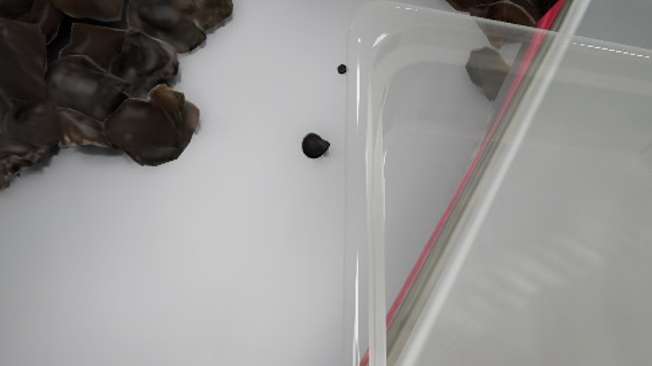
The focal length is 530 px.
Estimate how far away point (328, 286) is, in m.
0.252
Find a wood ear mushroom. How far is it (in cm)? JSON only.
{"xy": [149, 126], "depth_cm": 24.9}
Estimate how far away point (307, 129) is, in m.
0.282
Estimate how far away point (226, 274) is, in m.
0.243
